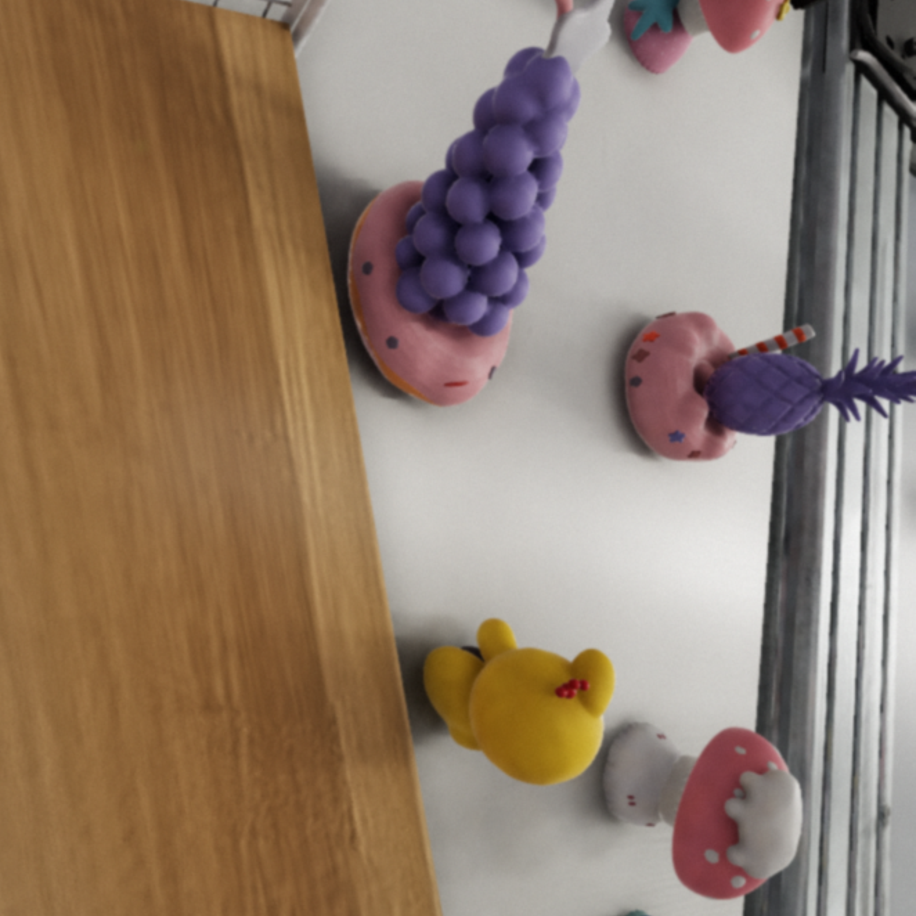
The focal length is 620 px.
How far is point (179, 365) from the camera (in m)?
0.143
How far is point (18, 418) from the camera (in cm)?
12.6
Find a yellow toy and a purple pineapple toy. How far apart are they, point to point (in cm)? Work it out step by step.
Yellow toy: pixel (514, 692), depth ≈ 15.6 cm
Purple pineapple toy: pixel (681, 385), depth ≈ 23.4 cm
Gap across the image ≈ 11.5 cm
Depth gap = 23.4 - 15.6 = 7.8 cm
Total distance = sqrt(gap across the image^2 + depth gap^2) = sqrt(11.5^2 + 7.8^2) = 13.9 cm
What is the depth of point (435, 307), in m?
0.177
